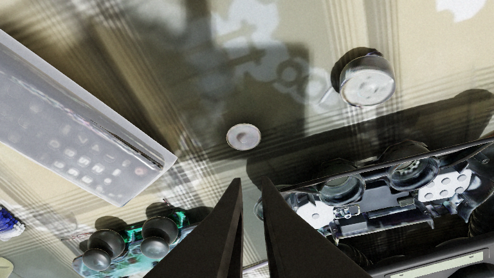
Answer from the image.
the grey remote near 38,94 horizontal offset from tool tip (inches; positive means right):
-4
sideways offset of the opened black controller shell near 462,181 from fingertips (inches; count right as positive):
6
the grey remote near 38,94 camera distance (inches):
5
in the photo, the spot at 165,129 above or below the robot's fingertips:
above
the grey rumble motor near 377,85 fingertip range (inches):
3
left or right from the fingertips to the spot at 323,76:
right
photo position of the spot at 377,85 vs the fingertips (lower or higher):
higher
